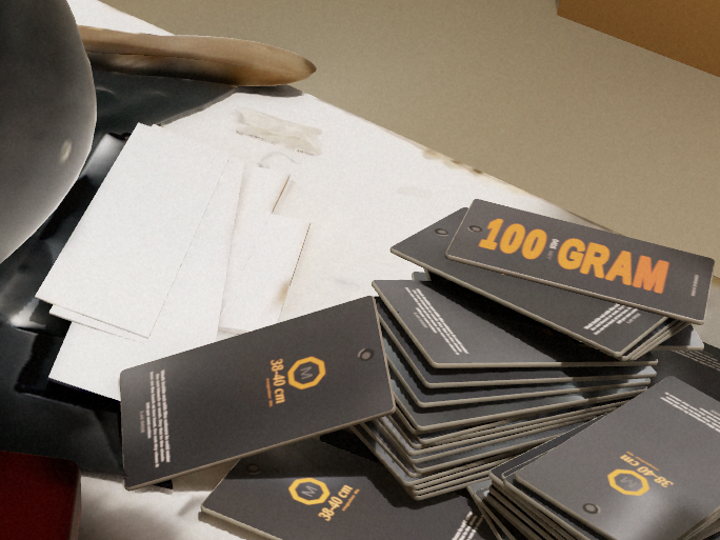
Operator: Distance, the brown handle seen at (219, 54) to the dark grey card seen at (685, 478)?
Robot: 35.3 centimeters
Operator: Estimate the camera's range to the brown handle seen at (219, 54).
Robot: 75.0 centimeters
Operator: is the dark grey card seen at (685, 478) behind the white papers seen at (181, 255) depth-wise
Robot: No
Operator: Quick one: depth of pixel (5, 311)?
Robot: 57.0 centimeters
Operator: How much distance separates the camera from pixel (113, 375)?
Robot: 53.6 centimeters
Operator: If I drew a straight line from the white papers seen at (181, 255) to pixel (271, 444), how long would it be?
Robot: 13.6 centimeters
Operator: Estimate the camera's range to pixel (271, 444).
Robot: 49.4 centimeters
